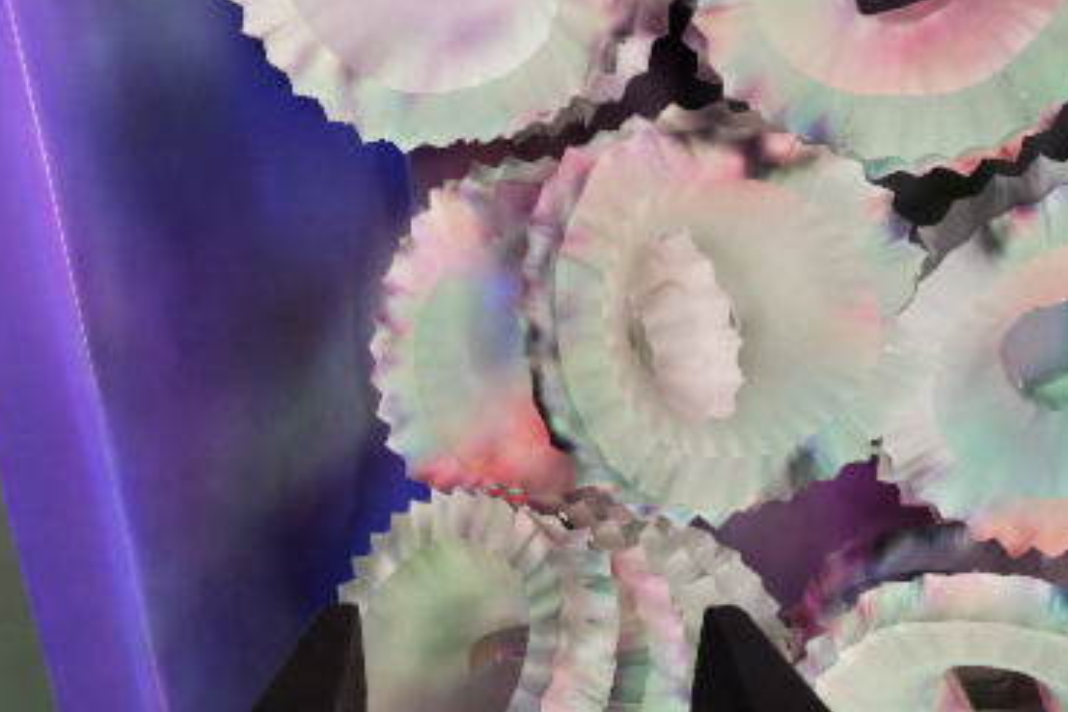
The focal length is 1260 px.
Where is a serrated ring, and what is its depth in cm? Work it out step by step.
Location: (788, 230)
Endpoints: (532, 376), (908, 230)
Size in pixels = √((908 − 532)² + (376 − 230)²) = 403 px
Real size ≈ 6.3 cm
Depth = focal length × real size / size in pixels = 1260 × 6.3 / 403 = 19.7 cm
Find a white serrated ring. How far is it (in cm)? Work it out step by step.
Location: (493, 15)
Endpoints: (243, 27), (633, 27)
Size in pixels = 633 − 243 = 390 px
Real size ≈ 6.0 cm
Depth = focal length × real size / size in pixels = 1260 × 6.0 / 390 = 19.4 cm
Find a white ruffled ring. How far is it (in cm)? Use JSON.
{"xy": [470, 583], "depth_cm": 21.4}
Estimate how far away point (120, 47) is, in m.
0.17
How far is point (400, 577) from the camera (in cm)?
21.8
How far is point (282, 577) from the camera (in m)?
0.22
